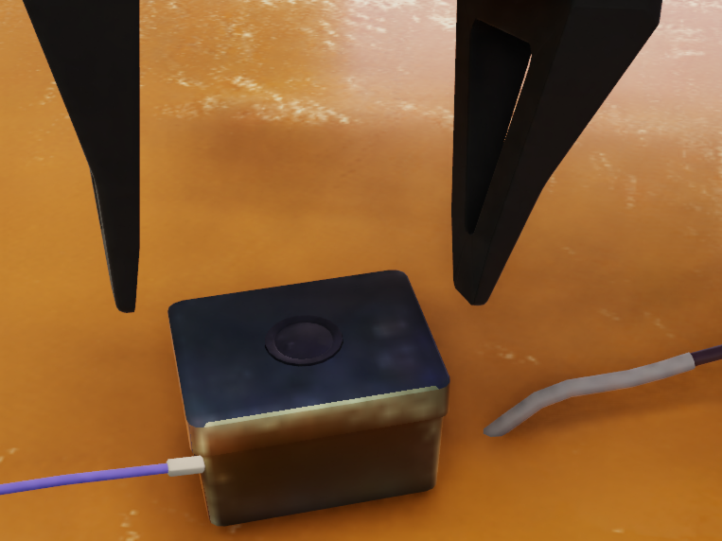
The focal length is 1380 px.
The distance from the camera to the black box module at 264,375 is 27.6 cm.
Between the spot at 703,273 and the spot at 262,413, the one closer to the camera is the spot at 262,413.
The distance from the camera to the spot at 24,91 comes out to 43.6 cm.
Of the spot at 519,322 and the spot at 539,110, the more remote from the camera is the spot at 519,322.
